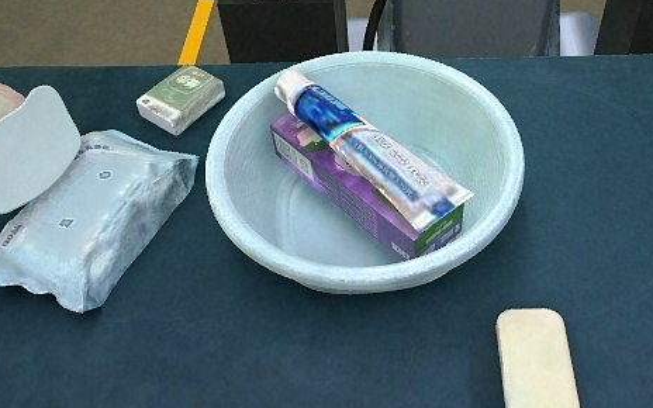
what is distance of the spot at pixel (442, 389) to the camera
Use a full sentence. The z-distance from the camera to the spot at pixel (442, 389) is 0.564 m.
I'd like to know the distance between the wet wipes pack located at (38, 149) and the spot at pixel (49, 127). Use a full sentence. The 3D distance between the wet wipes pack located at (38, 149) and the spot at pixel (49, 127) comes to 0.023 m.
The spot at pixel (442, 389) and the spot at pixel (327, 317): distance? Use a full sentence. The real-world distance between the spot at pixel (442, 389) and the spot at pixel (327, 317) is approximately 0.111 m.
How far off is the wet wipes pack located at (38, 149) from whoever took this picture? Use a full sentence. The depth of the wet wipes pack located at (38, 149) is 0.661 m.
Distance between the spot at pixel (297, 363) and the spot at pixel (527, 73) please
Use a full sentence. As the crow flies, the spot at pixel (297, 363) to the spot at pixel (527, 73) is 0.402 m.
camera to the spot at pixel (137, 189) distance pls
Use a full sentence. Seen from the camera, the spot at pixel (137, 189) lies at a depth of 0.662 m.
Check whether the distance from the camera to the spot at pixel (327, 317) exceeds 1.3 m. Nope.
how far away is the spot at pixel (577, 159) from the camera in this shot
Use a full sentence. In camera coordinates, the spot at pixel (577, 159) has a depth of 0.701 m.
